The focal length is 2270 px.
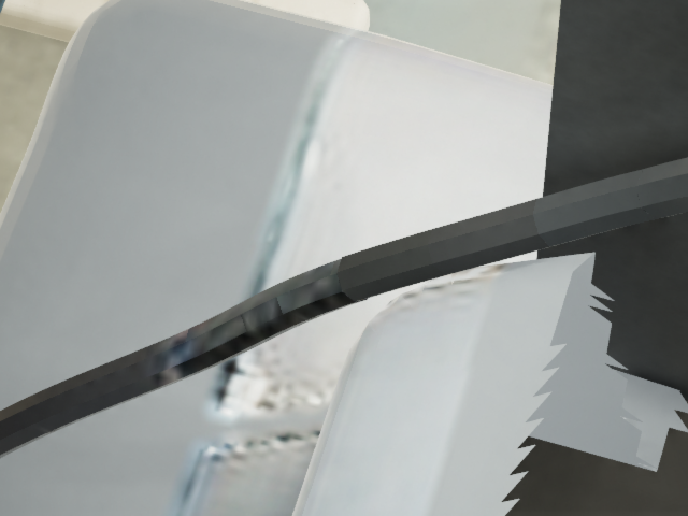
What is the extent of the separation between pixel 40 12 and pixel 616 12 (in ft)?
2.64

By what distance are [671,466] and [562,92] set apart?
41.8 centimetres

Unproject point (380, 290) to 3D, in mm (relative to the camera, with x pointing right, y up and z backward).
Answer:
(11, -10, -695)

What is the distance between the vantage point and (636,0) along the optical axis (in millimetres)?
616

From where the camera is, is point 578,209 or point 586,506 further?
point 586,506

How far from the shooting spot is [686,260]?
74.3cm

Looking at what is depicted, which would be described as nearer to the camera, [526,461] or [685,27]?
[685,27]

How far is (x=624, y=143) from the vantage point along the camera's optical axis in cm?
68.8

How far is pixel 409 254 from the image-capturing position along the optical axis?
2.232ft

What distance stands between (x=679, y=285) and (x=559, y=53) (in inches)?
5.33

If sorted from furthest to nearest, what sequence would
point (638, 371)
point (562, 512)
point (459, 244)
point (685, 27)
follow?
point (562, 512)
point (638, 371)
point (459, 244)
point (685, 27)

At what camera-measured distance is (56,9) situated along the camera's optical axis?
1.38 meters

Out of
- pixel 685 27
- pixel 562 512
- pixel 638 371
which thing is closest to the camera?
pixel 685 27

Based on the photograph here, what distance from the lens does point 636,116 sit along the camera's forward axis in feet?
2.20

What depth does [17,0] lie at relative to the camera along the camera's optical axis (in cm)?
138.6

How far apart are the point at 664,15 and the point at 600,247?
6.01 inches

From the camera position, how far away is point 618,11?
624 millimetres

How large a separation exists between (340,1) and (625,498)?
1.449ft

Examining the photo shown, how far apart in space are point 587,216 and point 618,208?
11 millimetres

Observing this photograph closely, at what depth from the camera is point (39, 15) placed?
4.540 feet

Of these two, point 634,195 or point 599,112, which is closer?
point 634,195

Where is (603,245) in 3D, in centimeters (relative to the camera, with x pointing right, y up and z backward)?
(8.6, 0.4, -75.5)

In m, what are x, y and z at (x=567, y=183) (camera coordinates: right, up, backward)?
(0.071, 0.024, -0.725)
